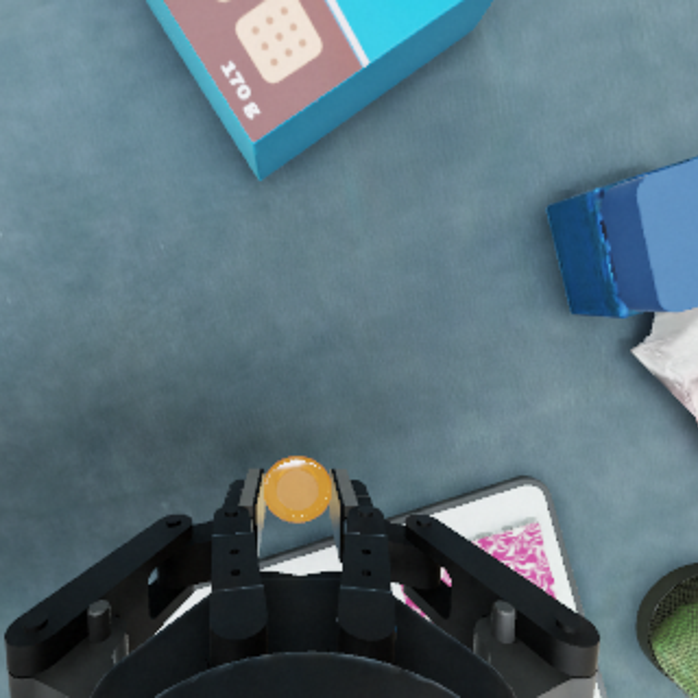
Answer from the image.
For the fingertips to be even with the black mesh pen holder seen at x=677, y=579, the arm must advance 6.1 centimeters.
On the wrist cam picture, the black mesh pen holder seen at x=677, y=579 is away from where the fingers aim, vertically, by 8.2 centimeters down.
The lateral move that lines the hand up with the black mesh pen holder seen at x=677, y=579 is 22.6 centimeters to the right.
